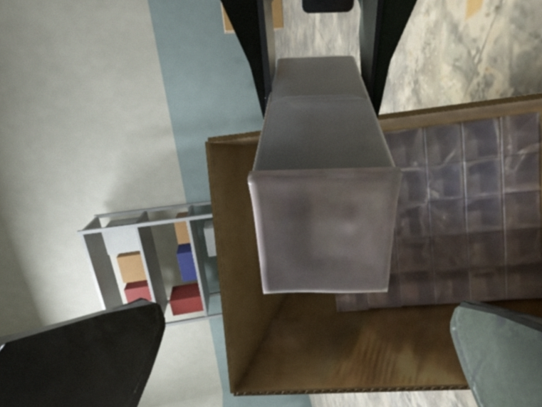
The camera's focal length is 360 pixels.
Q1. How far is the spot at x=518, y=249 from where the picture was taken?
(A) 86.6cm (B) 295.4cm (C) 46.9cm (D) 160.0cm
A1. (C) 46.9cm

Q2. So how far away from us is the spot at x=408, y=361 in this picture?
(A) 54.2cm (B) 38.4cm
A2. (B) 38.4cm

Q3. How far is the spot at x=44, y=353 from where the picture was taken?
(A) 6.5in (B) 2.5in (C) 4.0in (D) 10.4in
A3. (B) 2.5in

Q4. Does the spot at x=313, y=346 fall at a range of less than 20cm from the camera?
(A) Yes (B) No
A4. (B) No

